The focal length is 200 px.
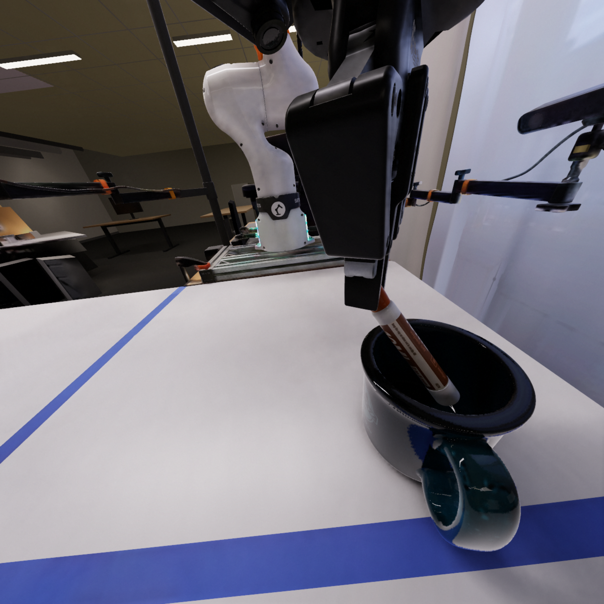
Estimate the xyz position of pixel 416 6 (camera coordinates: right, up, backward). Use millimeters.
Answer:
(37, 96, -64)

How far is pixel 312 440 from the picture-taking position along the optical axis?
0.629 feet

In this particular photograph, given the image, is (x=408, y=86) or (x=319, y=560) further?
(x=319, y=560)

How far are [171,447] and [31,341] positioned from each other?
471 millimetres

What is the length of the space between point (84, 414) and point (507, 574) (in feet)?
1.361

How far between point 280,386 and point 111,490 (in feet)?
0.560

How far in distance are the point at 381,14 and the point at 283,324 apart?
0.335 m

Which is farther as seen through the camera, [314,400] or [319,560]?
[314,400]

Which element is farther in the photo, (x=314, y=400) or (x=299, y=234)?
(x=299, y=234)

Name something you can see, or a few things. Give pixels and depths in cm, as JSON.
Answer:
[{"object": "marker", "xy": [393, 327], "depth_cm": 13.5}]

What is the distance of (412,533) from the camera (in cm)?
13.6

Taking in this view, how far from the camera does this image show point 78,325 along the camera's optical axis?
1.444ft

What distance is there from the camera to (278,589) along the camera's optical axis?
0.402 feet

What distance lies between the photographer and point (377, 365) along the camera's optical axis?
0.636 feet

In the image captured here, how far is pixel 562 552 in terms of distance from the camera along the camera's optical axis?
12.3cm

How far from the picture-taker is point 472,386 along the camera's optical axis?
0.167m

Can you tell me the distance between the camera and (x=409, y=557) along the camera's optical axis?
12.8 cm

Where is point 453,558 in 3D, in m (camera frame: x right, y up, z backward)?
(0.096, -0.163, -0.125)
